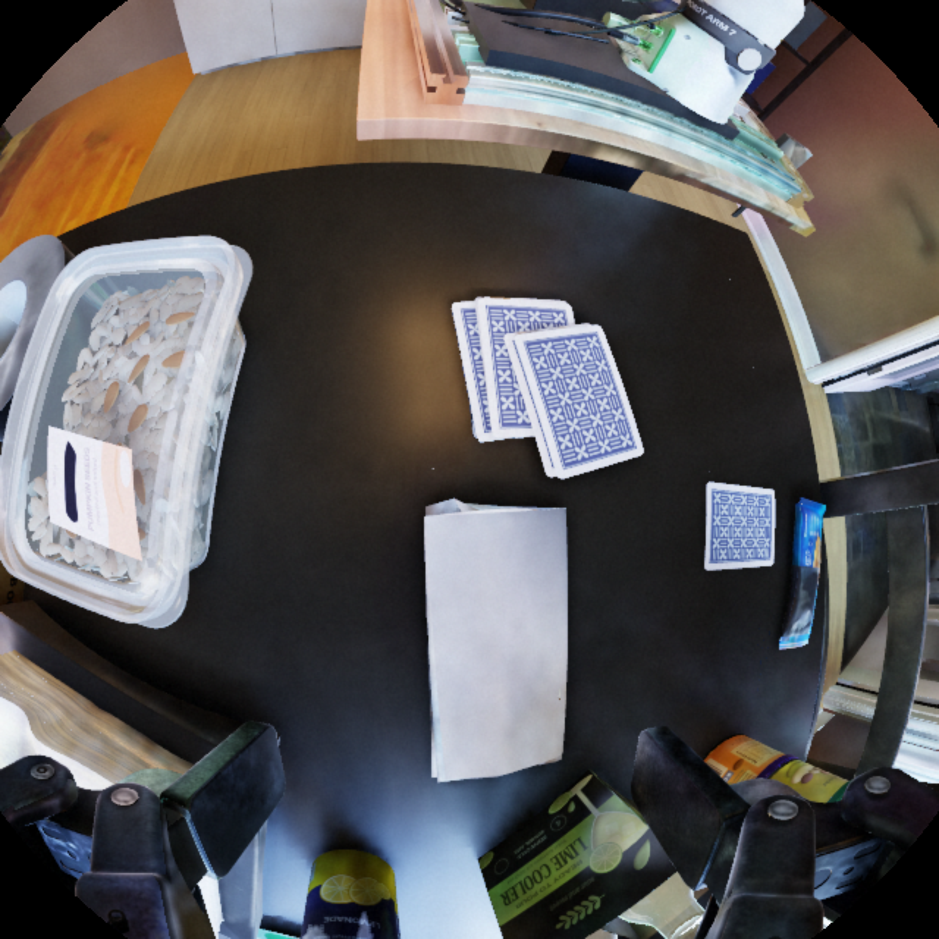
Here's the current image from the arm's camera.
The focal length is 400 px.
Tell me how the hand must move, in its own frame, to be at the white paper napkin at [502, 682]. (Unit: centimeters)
2 cm right, 3 cm down, 12 cm forward.
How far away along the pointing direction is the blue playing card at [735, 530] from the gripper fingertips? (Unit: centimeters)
Roughly 16 cm.
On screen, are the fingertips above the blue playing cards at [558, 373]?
No.
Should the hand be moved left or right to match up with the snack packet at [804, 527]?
Right.
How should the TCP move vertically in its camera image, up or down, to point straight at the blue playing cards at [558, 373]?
Up.
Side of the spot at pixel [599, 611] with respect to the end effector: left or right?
Right.
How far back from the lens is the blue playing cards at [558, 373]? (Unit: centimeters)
Roughly 23 cm.
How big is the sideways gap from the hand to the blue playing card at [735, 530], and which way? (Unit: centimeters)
20 cm right.
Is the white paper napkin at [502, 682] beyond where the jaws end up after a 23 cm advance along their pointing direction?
No.
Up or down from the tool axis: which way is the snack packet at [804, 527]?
Up.
